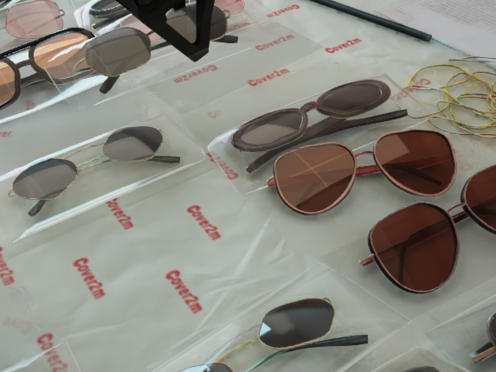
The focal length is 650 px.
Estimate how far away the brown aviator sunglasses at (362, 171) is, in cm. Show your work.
Real size ≈ 14.0 cm
Edge pixels: (267, 186), (455, 158)
Size in the image = √((455 − 267)² + (186 − 158)²) = 190 px
Distance from the camera = focal length × real size ÷ size in the image = 650 × 14.0 ÷ 190 = 47.9 cm
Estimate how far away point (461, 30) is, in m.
0.642
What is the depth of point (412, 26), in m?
0.654
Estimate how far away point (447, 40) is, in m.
0.631
